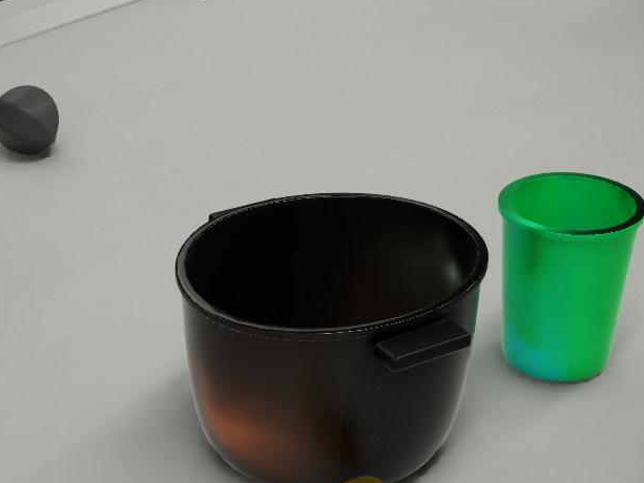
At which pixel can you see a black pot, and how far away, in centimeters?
[294,320], 69.3 centimeters

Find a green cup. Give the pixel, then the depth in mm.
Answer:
(557, 239), 657 mm

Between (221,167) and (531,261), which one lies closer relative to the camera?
(531,261)

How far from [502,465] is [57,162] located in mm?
355

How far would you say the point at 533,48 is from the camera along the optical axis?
1.075 meters

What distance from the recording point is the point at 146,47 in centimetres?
105.5

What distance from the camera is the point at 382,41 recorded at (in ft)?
3.541

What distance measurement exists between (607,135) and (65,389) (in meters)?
0.401

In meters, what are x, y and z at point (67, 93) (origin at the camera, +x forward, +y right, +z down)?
(0.979, -0.154, -0.089)

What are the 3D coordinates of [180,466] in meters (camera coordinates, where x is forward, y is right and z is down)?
(0.631, -0.055, 0.088)

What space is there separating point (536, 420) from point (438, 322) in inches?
4.18

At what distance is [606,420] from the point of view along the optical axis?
2.208 ft

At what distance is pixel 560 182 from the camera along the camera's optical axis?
0.706 m

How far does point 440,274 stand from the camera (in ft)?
2.171

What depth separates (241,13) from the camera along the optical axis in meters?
1.123

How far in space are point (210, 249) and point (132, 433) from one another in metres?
0.081

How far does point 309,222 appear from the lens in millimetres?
674

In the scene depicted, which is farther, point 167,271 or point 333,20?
point 333,20

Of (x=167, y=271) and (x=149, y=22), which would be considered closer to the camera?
(x=167, y=271)
